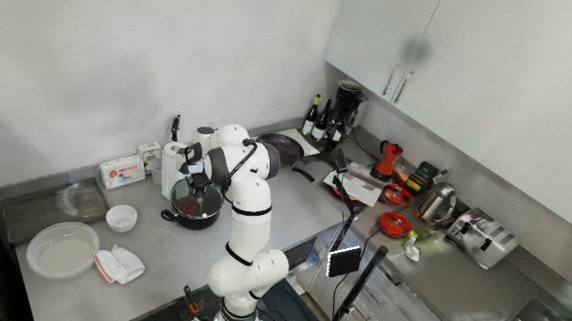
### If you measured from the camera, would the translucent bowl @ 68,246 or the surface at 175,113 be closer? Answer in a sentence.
Of the translucent bowl @ 68,246 and the surface at 175,113, the one in front from the camera's view is the translucent bowl @ 68,246.

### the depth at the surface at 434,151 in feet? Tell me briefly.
The surface at 434,151 sits 7ft from the camera.

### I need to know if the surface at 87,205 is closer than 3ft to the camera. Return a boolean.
False

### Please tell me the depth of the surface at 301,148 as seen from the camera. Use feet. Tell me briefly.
Measured from the camera, the surface at 301,148 is 7ft away.

